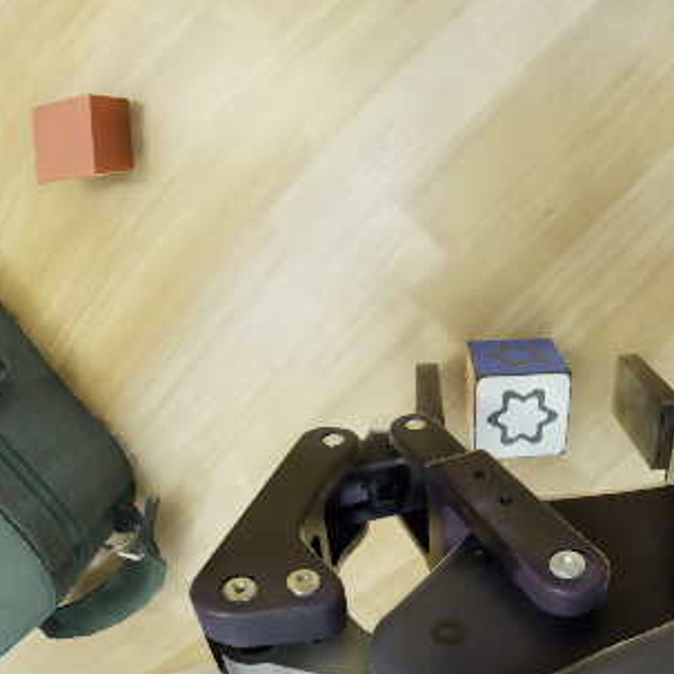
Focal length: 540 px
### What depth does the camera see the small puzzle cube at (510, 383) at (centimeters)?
roughly 15.1 centimetres

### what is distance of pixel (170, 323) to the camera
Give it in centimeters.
roughly 19.4 centimetres

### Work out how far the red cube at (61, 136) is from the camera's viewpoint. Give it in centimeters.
roughly 15.0 centimetres

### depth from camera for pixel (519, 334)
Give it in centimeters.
roughly 17.6 centimetres

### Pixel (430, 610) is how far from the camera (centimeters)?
roughly 7.3 centimetres

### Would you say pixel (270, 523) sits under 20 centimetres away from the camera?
yes

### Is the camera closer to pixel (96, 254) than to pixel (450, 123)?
no

